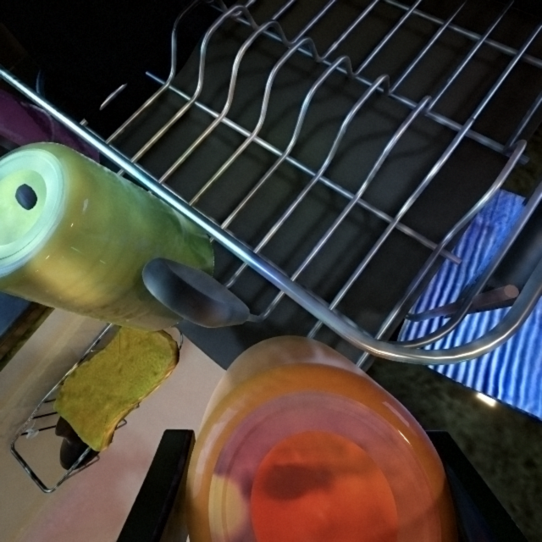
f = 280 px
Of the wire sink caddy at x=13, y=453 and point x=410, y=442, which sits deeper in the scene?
the wire sink caddy at x=13, y=453
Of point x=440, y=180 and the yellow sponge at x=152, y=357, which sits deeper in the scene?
the yellow sponge at x=152, y=357
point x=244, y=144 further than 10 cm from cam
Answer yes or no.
yes
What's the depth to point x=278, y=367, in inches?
about 2.7 in
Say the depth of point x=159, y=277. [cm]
about 9.2 cm
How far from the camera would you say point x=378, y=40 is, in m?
about 0.249 m
